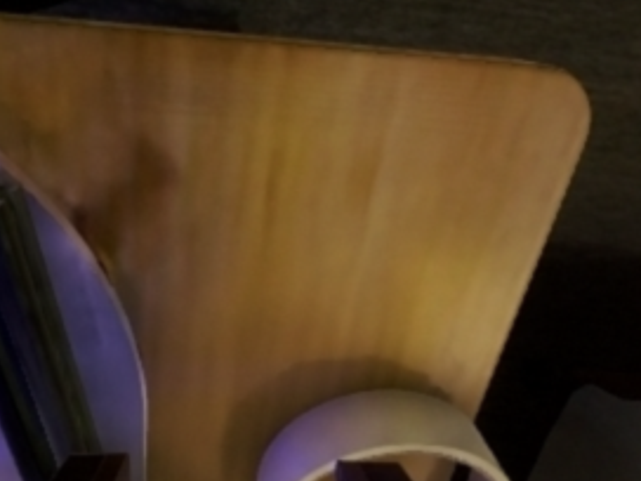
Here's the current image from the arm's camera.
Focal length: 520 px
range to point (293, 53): 13.3 centimetres
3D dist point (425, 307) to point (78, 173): 11.2 centimetres
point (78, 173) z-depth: 13.2 centimetres
